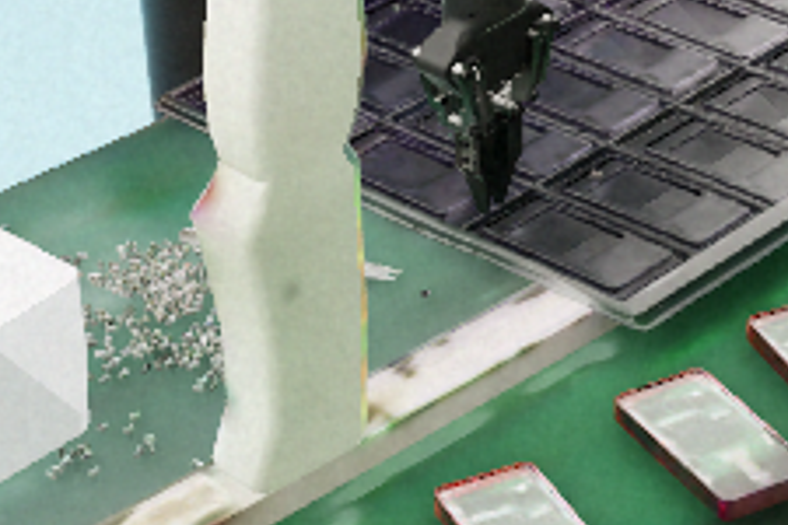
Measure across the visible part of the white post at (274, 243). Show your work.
Real span: about 8.6 cm
Edges: (200, 243), (363, 243)
Apparent span = 363 - 200 = 163 px
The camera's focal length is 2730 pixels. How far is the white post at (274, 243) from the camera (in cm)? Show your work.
Depth = focal length * real span / apparent span = 2730 * 8.6 / 163 = 144.0 cm
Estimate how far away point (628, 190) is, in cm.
171.4
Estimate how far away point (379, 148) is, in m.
1.767
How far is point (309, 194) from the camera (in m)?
1.388
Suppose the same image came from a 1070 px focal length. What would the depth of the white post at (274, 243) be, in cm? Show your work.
Depth = focal length * real span / apparent span = 1070 * 8.6 / 163 = 56.5 cm
